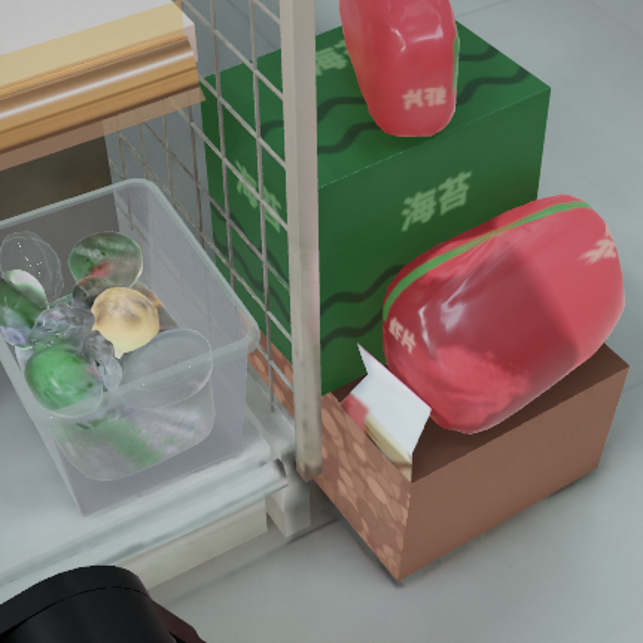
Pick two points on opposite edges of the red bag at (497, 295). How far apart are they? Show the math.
Physical size ≈ 12.8 cm
Opposite edges: (457, 235), (555, 382)
Apparent size = √((555 − 457)² + (382 − 235)²) = 177 px
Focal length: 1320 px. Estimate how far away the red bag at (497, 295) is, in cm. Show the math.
Distance = focal length × physical size / apparent size = 1320 × 12.8 / 177 = 95.5 cm
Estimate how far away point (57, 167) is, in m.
0.983
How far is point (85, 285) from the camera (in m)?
0.915
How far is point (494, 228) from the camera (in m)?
0.954
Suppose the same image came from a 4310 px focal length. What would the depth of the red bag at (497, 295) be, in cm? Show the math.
Distance = focal length × physical size / apparent size = 4310 × 12.8 / 177 = 311.7 cm
